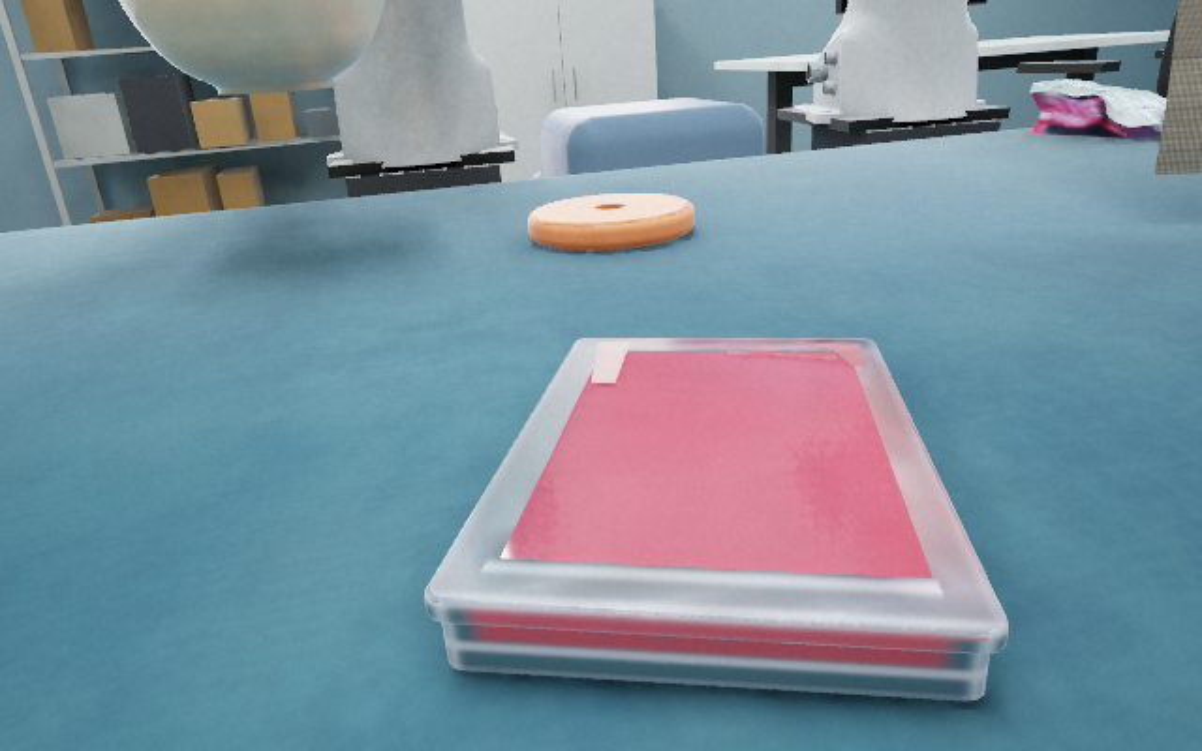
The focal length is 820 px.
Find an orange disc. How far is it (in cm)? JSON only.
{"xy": [658, 218], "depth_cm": 39.8}
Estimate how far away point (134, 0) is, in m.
0.330
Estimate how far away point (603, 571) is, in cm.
13.0
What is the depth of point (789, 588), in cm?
12.3
